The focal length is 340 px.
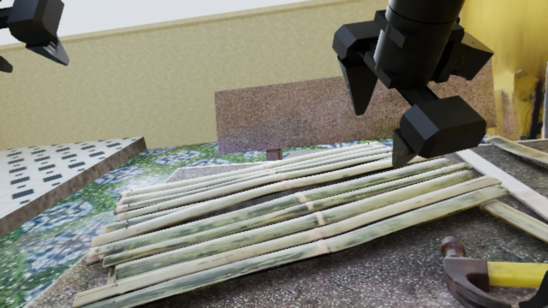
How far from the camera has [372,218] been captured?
46.9cm

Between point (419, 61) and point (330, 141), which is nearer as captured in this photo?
point (419, 61)

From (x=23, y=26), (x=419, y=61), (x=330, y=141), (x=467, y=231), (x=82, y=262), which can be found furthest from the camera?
(x=330, y=141)

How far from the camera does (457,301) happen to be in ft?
1.135

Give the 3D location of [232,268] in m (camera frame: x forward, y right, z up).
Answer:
(0.404, -0.049, -0.135)

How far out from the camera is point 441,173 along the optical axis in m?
0.579

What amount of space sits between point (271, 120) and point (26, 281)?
53.58 inches

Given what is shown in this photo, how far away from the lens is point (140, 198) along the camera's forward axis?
2.120 ft

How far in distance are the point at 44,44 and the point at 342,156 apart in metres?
0.562

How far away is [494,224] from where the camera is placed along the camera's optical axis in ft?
1.561

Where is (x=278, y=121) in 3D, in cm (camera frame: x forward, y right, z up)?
(139.7, 1.9, 13.1)

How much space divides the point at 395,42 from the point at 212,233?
1.131ft

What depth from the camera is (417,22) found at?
0.271m

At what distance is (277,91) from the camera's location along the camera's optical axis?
4.596 ft

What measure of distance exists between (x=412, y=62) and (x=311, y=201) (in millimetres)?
300

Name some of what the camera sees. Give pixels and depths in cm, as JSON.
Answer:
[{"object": "green bamboo slat panel", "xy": [433, 182], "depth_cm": 54.3}, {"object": "loose bamboo strip", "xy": [540, 161], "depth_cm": 60.5}]

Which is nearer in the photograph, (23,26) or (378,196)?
(23,26)

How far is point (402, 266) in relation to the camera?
414 mm
